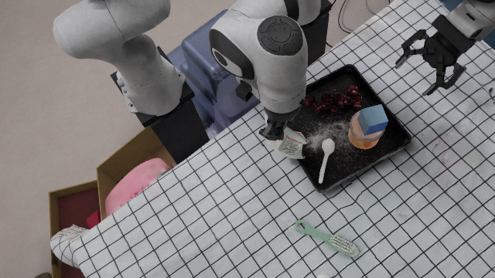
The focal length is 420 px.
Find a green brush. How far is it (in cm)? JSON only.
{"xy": [339, 241], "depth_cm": 100.4}
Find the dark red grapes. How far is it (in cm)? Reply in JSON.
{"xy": [353, 89], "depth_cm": 112.6}
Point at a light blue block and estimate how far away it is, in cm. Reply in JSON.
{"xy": [368, 120], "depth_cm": 100.6}
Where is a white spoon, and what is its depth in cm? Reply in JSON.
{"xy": [328, 149], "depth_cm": 110.0}
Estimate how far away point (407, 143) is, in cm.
106.2
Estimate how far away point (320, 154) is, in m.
1.11
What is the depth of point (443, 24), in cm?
87.3
